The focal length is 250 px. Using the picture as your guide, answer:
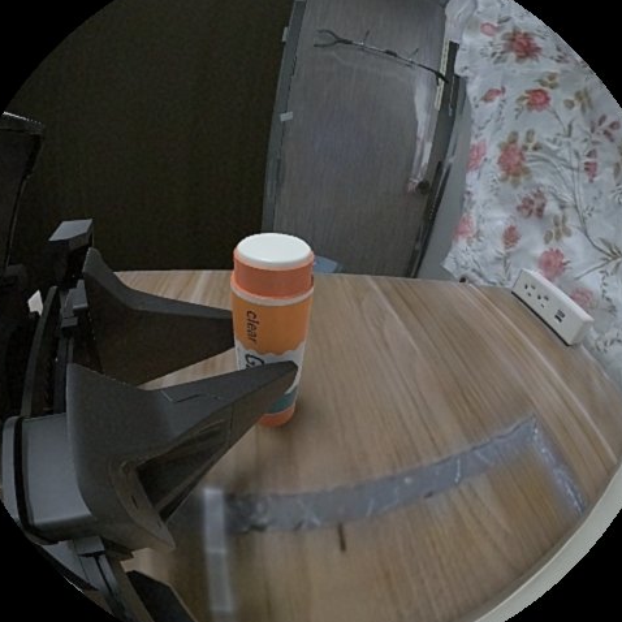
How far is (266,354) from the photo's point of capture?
8.5 centimetres

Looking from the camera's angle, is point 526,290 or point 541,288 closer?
point 541,288

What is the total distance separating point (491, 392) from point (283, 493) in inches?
6.39

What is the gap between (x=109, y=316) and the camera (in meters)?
0.069

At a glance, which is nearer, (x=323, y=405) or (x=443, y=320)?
(x=323, y=405)

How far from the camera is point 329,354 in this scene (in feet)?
0.558

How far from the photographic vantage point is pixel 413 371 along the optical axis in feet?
0.541

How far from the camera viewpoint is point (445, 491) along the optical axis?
3.68 inches

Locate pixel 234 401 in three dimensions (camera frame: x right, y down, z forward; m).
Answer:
(-0.020, 0.024, 0.062)

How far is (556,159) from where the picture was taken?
0.747 ft

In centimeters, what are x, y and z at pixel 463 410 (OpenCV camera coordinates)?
(10.1, 6.7, 13.8)

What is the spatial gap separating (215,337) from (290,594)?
0.113 m

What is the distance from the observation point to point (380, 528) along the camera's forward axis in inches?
3.13

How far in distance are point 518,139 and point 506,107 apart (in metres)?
0.078

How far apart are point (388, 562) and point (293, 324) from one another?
0.362 ft

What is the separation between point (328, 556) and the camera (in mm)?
69

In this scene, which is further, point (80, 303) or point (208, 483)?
point (208, 483)
